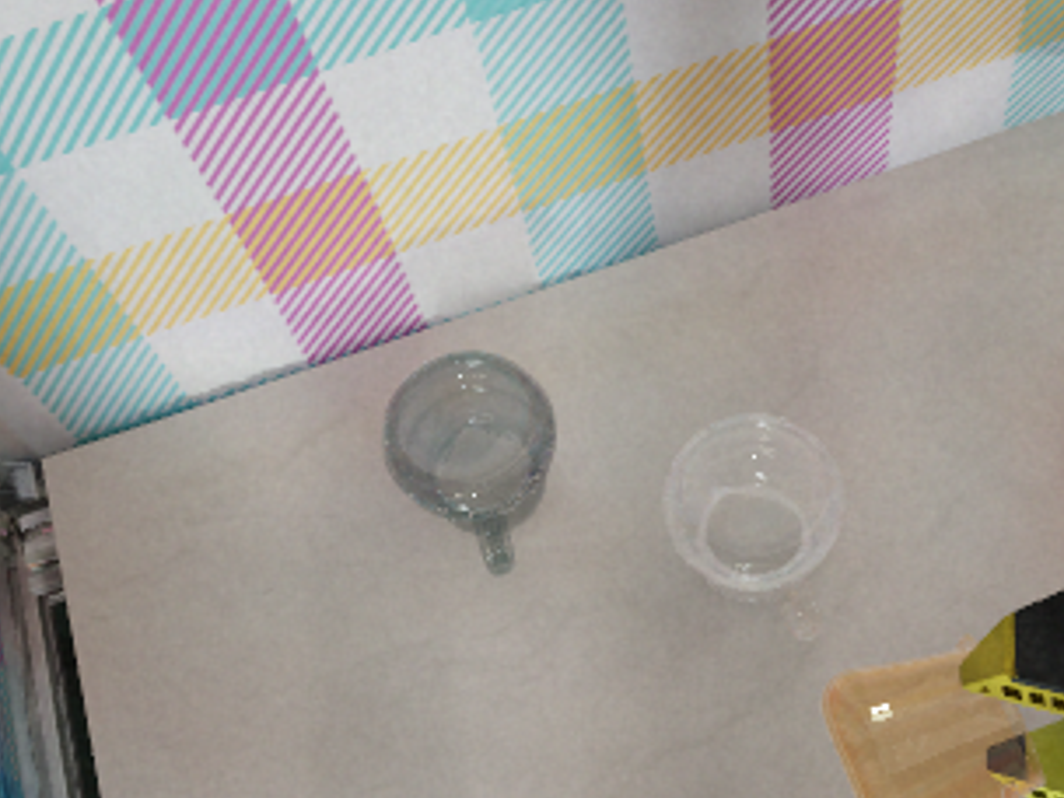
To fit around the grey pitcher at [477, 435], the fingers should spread 12.2 centimetres.
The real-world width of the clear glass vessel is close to 10.4 centimetres.
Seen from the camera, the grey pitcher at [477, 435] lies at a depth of 88.0 centimetres.
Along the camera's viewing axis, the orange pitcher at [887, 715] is 68.5 centimetres out.
